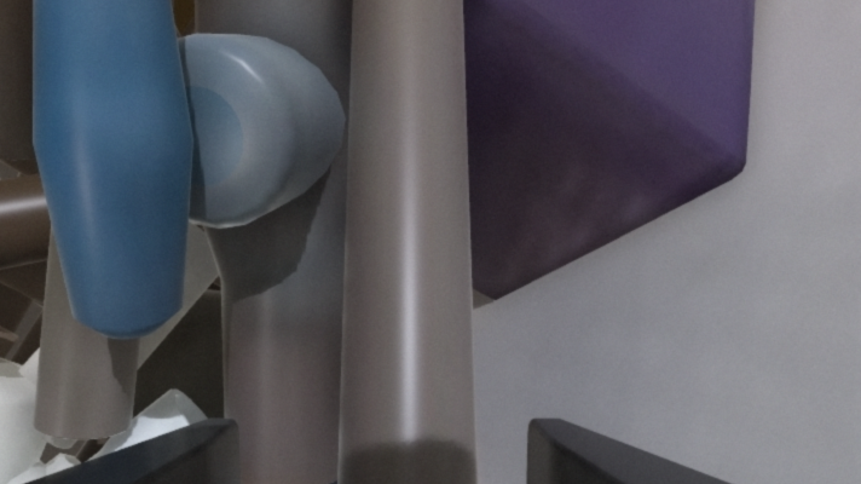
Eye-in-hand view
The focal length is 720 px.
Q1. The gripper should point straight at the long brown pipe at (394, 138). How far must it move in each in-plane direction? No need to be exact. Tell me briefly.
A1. Translate 0 cm right and 4 cm up.

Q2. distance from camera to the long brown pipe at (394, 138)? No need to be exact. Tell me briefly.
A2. The camera is 11 cm from the long brown pipe at (394, 138).

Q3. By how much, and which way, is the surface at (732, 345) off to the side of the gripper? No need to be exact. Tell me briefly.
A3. 6 cm right or so.

